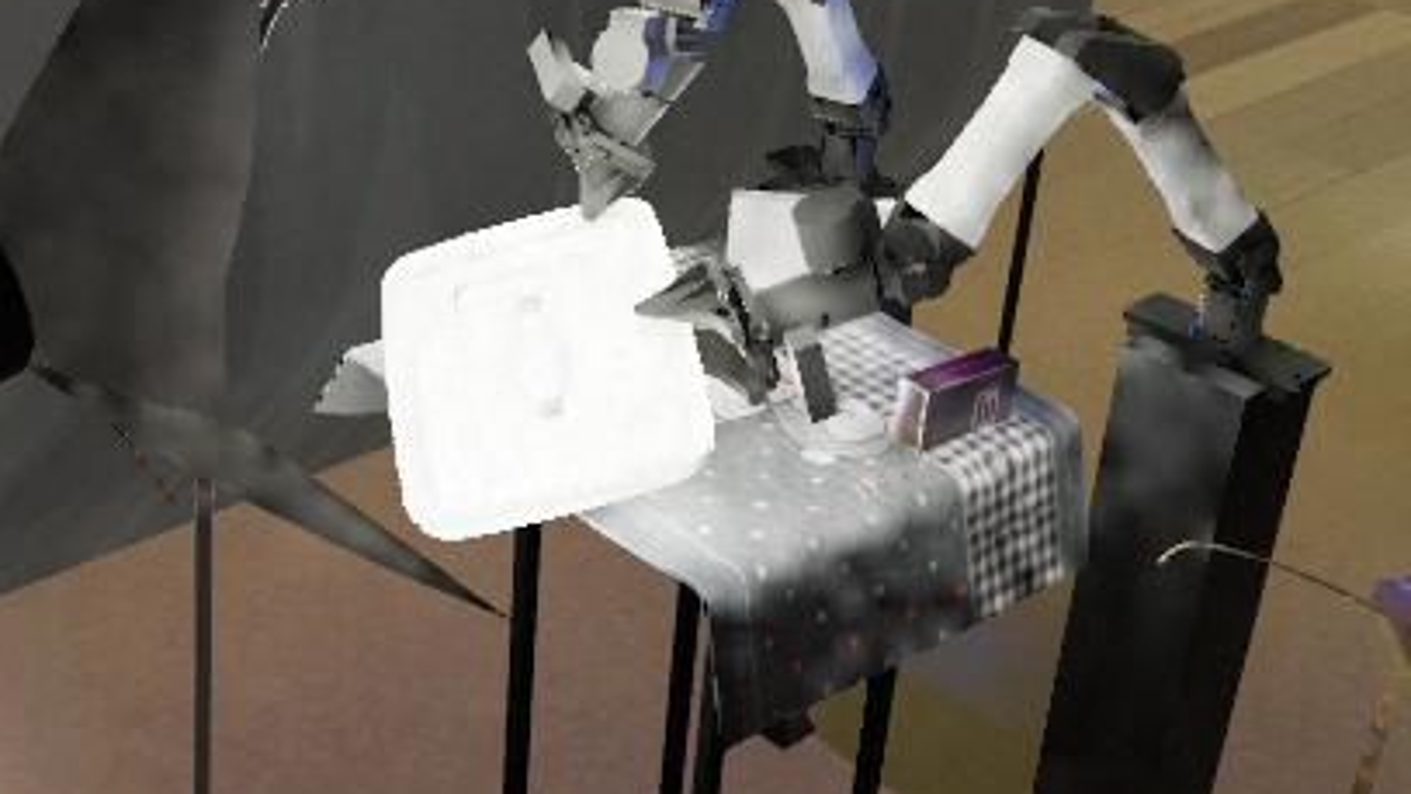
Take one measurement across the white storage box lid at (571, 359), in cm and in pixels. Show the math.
Physical size ≈ 28.6 cm
Edge pixels: (388, 405), (693, 329)
Size in the image = sqrt((693 - 388)^2 + (405 - 329)^2) = 314 px
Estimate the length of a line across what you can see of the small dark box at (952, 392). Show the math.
Physical size ≈ 7.2 cm
Edge pixels: (943, 364), (967, 436)
Size in the image = sqrt((967 - 943)^2 + (436 - 364)^2) = 76 px
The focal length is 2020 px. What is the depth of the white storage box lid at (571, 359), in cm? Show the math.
Depth = focal length * physical size / size in the image = 2020 * 28.6 / 314 = 184.0 cm
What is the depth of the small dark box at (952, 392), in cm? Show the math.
Depth = focal length * physical size / size in the image = 2020 * 7.2 / 76 = 191.4 cm
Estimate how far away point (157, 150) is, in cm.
156.2
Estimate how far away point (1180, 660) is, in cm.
208.6
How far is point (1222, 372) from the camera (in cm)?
198.6
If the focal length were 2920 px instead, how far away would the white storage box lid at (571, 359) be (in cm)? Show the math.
Depth = focal length * physical size / size in the image = 2920 * 28.6 / 314 = 266.0 cm
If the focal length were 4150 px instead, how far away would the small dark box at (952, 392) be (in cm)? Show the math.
Depth = focal length * physical size / size in the image = 4150 * 7.2 / 76 = 393.2 cm
